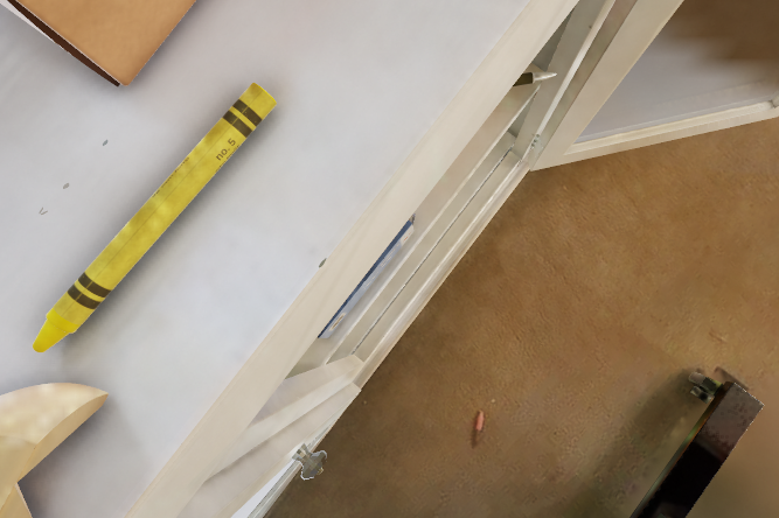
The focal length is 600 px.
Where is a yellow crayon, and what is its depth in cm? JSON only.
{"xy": [104, 281], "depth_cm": 15.5}
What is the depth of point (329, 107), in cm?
16.8
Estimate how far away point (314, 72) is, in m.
0.169
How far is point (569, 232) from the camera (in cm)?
126.1
